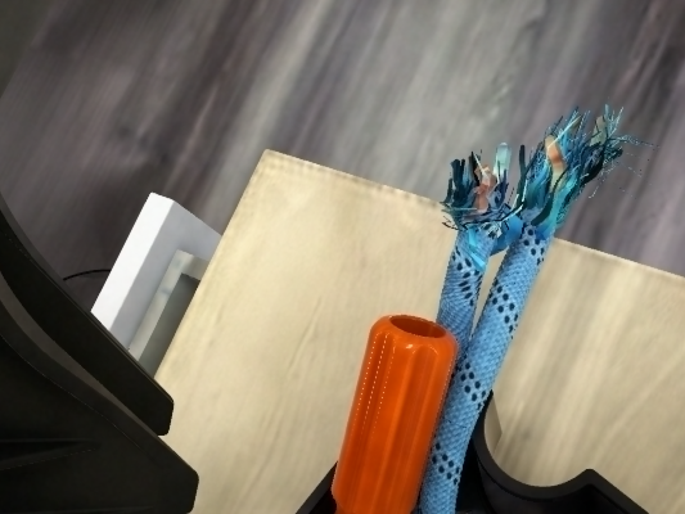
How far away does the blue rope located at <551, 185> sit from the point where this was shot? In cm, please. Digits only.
31.1
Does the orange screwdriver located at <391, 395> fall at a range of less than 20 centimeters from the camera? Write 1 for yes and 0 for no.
0
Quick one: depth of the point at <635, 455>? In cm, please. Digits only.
34.0
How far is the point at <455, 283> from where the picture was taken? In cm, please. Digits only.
29.7
